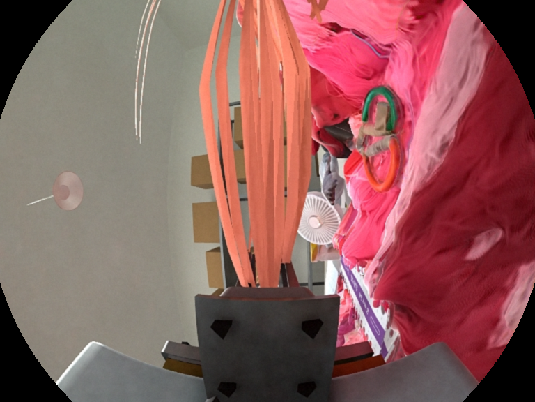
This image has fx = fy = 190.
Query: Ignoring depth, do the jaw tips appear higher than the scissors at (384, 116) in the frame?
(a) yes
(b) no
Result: (b) no
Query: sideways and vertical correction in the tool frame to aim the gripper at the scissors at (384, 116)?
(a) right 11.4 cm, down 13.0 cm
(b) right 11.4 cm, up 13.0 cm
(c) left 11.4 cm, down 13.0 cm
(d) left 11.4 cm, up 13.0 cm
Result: (b) right 11.4 cm, up 13.0 cm
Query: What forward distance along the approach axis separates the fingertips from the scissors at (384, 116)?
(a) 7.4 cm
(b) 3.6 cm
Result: (b) 3.6 cm
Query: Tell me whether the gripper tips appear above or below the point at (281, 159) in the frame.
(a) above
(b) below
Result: (b) below
